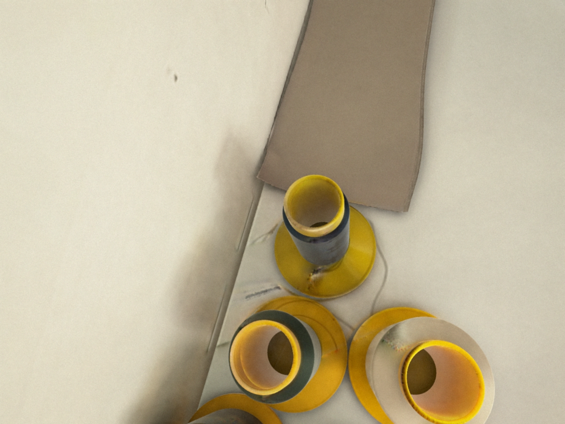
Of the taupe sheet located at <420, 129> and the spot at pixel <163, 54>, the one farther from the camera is the taupe sheet located at <420, 129>.
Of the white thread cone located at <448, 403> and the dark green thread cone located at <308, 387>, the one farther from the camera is the dark green thread cone.
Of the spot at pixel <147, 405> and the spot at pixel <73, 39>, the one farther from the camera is the spot at pixel <147, 405>.
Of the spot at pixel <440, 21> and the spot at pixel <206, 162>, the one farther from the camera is the spot at pixel <440, 21>.
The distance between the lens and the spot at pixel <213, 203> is 8.4 inches.
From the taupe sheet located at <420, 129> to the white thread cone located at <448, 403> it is 7.2 inches.
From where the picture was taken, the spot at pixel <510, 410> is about 8.1 inches away.
